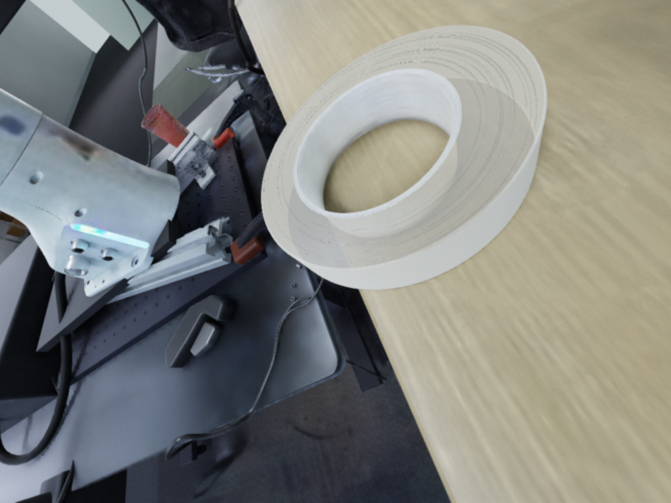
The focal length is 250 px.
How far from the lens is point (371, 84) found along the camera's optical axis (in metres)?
0.135

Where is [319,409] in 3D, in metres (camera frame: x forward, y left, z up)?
(0.926, 0.070, -0.581)

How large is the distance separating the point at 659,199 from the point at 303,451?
3.662ft

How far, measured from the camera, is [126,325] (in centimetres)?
35.1

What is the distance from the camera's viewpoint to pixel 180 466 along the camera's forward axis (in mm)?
1090

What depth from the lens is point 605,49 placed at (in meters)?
0.121

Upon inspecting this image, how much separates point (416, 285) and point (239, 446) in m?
1.269

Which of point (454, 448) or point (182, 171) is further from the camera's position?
point (182, 171)

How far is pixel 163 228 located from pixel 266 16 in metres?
0.290

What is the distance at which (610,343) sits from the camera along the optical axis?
0.090 metres

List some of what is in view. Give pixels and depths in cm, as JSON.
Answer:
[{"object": "red cup", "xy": [165, 121], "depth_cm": 41.4}, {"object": "dark grey angular block", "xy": [199, 324], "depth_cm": 28.5}, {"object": "large tape roll", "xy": [497, 114], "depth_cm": 9.9}, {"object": "black cord", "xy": [243, 51], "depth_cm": 39.7}]

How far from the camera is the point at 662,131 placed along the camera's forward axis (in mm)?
103

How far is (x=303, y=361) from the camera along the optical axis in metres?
0.234

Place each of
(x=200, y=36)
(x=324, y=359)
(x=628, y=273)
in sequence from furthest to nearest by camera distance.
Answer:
(x=200, y=36)
(x=324, y=359)
(x=628, y=273)

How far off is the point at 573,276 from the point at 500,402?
2.03 inches

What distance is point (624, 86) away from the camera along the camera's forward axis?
0.371 ft

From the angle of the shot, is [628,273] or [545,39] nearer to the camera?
[628,273]

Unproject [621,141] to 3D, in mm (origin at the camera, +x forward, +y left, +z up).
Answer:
(107, -106, 42)
